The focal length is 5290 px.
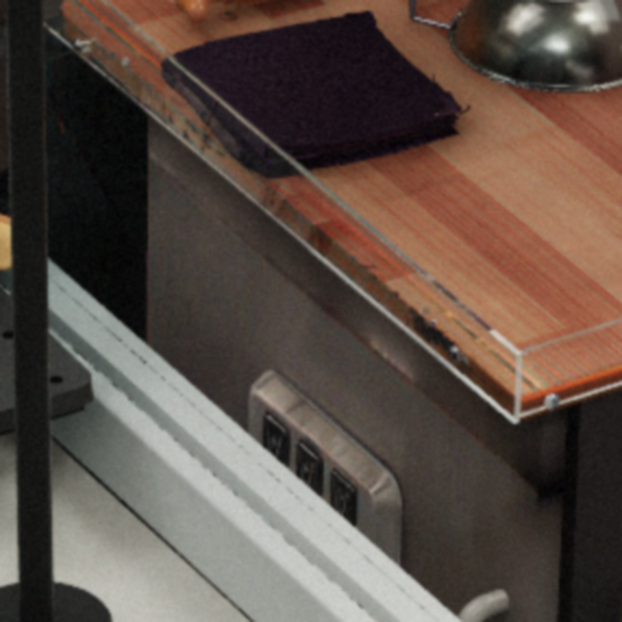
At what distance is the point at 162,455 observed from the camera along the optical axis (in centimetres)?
215.1

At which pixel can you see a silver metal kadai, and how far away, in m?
(590,38), 2.404 m

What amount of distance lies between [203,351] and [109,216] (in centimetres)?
17.9

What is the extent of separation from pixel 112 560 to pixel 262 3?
40.6 cm

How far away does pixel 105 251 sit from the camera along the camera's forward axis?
2649mm

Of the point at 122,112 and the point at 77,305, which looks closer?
the point at 77,305

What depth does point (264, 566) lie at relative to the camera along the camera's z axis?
6.880ft

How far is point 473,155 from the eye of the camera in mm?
2355

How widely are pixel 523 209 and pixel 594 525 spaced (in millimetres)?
154

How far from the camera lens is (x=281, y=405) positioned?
7.882 feet

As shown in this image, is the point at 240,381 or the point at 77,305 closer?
the point at 77,305

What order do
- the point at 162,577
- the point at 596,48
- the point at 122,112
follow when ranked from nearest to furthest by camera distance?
the point at 162,577 → the point at 596,48 → the point at 122,112

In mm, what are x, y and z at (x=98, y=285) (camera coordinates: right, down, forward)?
(-106, -13, 2657)

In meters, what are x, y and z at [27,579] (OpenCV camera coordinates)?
(-0.111, 0.105, 2.080)

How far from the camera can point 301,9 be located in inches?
97.24

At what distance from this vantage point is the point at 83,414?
2202 mm

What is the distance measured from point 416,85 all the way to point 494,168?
64 mm

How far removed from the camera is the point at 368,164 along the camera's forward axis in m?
2.35
